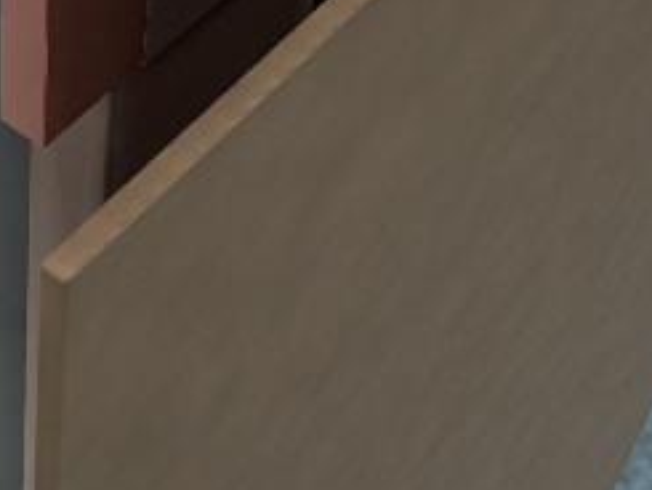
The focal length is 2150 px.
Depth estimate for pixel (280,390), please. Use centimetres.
Maybe 36.9 centimeters.
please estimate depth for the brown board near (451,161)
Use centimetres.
Close to 37.8 centimeters.
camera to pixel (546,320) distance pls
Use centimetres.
54.4 centimeters.
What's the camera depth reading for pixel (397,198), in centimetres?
Estimated at 36.3 centimeters.
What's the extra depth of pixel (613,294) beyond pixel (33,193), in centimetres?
About 29.9 centimeters.
